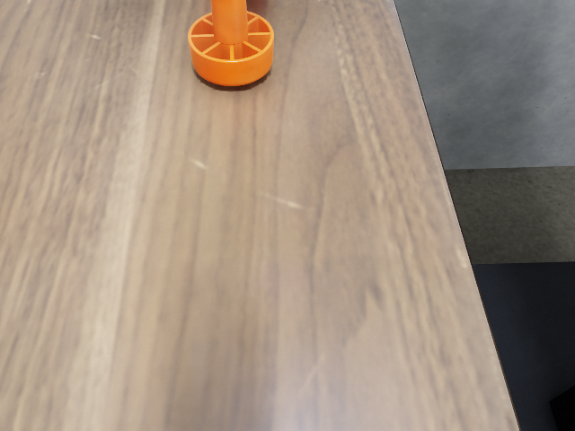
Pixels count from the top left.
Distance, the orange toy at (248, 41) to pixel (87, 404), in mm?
143
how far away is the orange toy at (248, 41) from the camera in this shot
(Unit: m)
0.206
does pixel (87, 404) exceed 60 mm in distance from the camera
yes
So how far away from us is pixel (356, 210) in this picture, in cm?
17.5
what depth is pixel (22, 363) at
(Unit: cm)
14.2
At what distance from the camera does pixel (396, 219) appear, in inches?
6.8
